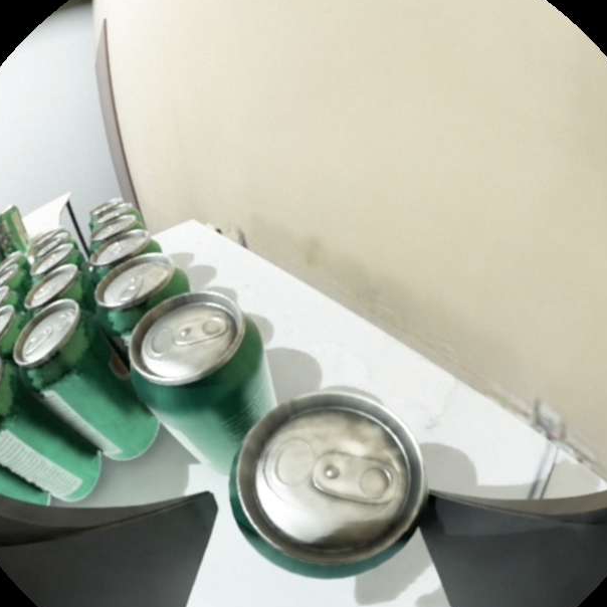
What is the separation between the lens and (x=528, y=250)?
0.171 m

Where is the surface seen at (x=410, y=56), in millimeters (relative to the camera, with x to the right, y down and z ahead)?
(91, -216, 156)

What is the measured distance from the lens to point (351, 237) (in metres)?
0.329

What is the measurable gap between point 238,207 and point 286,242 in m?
0.152

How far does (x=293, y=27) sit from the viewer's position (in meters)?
0.207

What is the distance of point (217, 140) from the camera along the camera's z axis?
1.471 feet

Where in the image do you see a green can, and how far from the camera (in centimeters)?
(224, 365), 9.9 centimeters

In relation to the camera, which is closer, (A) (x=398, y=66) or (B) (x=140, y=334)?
(B) (x=140, y=334)

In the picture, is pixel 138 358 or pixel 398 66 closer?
pixel 138 358

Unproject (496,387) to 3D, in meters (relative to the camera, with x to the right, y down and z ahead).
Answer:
(0.222, 0.094, 0.248)

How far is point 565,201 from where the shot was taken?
5.00 inches

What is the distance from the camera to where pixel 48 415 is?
11.1 cm

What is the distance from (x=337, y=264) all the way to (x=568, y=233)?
286 millimetres

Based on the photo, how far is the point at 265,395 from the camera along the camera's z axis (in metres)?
0.125

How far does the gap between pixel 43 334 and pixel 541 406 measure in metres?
0.434

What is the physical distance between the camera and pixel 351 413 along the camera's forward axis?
0.082 m

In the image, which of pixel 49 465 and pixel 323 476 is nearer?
pixel 323 476

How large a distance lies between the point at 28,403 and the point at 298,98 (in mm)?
387
